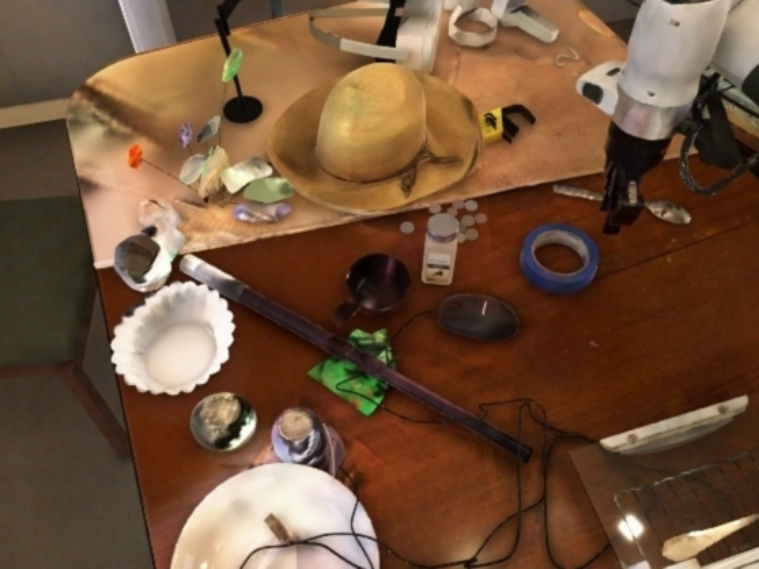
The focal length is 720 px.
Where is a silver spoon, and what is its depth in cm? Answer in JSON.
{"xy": [659, 206], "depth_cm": 109.9}
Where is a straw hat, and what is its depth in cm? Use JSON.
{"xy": [401, 136], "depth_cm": 108.3}
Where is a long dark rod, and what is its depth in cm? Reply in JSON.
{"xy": [230, 290], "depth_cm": 100.2}
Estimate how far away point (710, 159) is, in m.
0.826
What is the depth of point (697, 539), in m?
0.736
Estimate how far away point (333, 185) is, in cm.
114.1
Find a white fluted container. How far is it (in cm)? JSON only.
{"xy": [174, 361], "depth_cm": 95.7}
